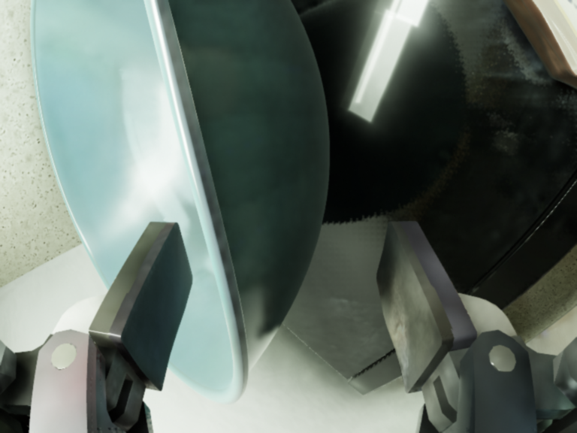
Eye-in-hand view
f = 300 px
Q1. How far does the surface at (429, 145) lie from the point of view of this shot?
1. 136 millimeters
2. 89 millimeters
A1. 1

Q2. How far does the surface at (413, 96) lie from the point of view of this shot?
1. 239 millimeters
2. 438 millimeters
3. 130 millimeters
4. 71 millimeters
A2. 3

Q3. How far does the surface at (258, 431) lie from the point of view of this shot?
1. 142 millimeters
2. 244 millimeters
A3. 2

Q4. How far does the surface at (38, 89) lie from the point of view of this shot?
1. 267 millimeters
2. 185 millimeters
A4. 2

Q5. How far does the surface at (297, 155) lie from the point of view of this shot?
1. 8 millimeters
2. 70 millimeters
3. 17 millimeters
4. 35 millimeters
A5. 2

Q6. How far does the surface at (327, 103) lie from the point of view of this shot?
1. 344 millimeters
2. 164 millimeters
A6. 2

